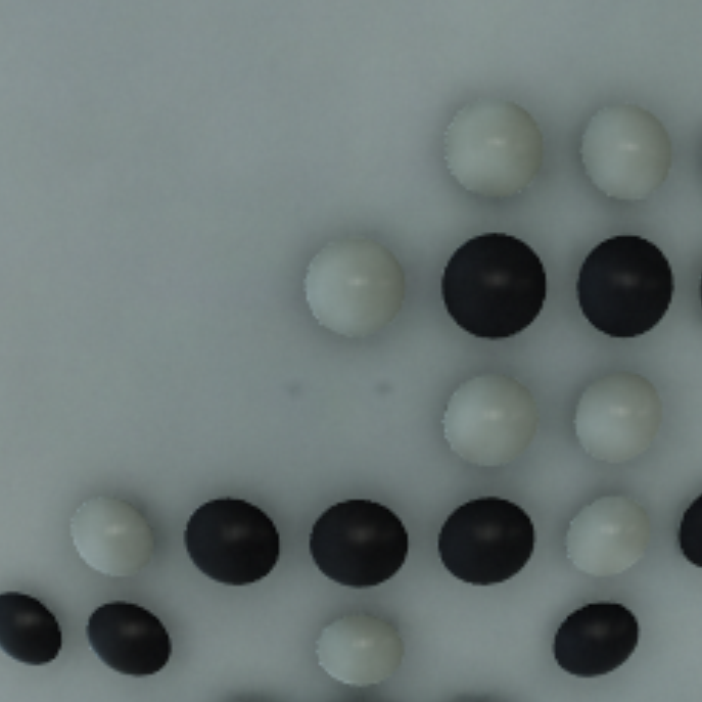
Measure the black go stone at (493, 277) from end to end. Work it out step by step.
True span ≈ 1.8 cm
Opposite edges: (493, 232), (493, 340)
Span in the image = 340 − 232 = 108 px
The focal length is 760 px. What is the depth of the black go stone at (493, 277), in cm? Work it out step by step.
Depth = focal length × true span ÷ span in the image = 760 × 1.8 ÷ 108 = 12.7 cm
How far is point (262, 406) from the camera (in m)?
0.135
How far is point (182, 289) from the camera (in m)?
0.131
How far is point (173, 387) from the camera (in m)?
0.134
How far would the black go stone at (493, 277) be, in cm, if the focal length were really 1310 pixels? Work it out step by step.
Depth = focal length × true span ÷ span in the image = 1310 × 1.8 ÷ 108 = 21.8 cm
